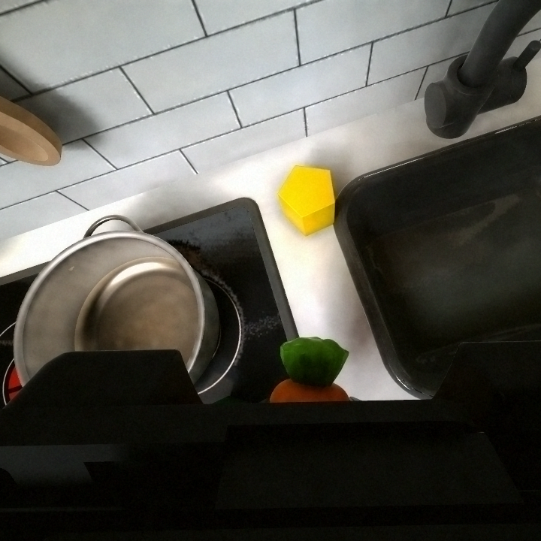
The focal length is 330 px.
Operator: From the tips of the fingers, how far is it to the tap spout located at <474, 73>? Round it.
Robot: about 23 cm
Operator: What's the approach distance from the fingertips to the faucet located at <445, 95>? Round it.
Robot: about 16 cm
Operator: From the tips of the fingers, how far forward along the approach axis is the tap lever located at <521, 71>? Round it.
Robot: about 16 cm
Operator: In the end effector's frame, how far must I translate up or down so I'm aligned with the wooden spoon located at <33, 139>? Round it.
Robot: 11 cm up
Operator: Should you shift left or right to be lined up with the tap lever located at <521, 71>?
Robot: right
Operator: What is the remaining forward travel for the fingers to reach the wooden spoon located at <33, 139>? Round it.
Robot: about 8 cm
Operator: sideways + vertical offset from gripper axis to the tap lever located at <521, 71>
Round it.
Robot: 15 cm to the right and 14 cm up
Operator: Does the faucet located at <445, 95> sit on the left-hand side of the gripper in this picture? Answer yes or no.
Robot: no
